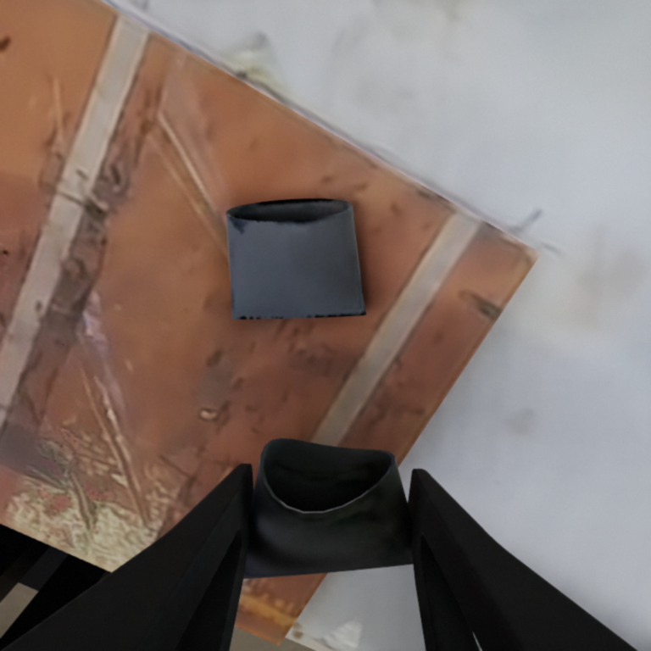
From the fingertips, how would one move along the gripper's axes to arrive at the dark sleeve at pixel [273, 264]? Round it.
left by 2 cm / up by 5 cm / forward by 3 cm
